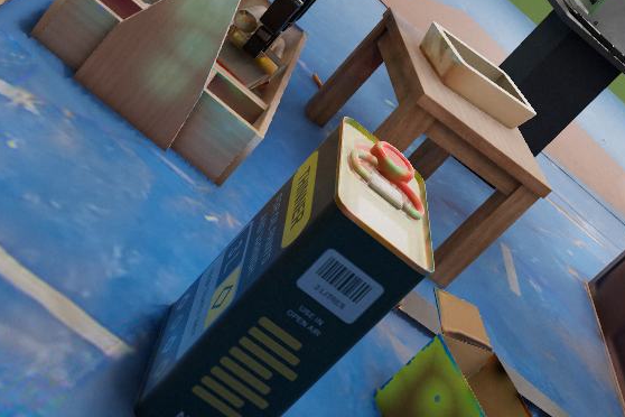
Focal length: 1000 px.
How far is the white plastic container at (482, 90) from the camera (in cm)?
137.6
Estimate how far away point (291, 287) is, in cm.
68.9
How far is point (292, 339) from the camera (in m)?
0.70
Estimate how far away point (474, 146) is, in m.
1.25
